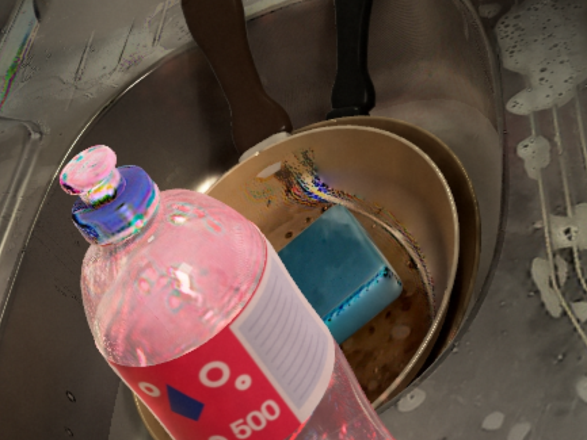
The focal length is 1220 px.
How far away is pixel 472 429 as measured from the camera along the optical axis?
50.8 cm

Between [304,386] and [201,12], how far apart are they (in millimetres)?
528

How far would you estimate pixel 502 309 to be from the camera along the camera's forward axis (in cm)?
55.1

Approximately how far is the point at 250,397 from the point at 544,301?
21.9 centimetres

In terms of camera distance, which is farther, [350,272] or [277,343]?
[350,272]

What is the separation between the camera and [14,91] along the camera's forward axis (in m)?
0.976

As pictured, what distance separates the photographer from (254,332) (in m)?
0.356

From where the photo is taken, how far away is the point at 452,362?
54.1 cm

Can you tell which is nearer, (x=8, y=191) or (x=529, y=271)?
(x=529, y=271)

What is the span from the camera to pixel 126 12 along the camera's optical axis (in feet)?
3.235

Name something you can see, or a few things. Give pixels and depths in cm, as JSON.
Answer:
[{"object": "pink dish soap bottle", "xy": [218, 396], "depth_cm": 35.9}]

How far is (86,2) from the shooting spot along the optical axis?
104.3 cm

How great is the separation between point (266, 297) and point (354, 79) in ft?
1.519

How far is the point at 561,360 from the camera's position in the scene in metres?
0.513

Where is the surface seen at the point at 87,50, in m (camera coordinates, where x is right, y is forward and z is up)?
(-0.163, 0.968, 0.134)

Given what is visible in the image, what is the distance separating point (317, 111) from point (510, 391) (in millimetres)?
431

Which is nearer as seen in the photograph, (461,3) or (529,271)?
(529,271)

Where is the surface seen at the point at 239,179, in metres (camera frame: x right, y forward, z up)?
(-0.036, 0.809, 0.027)
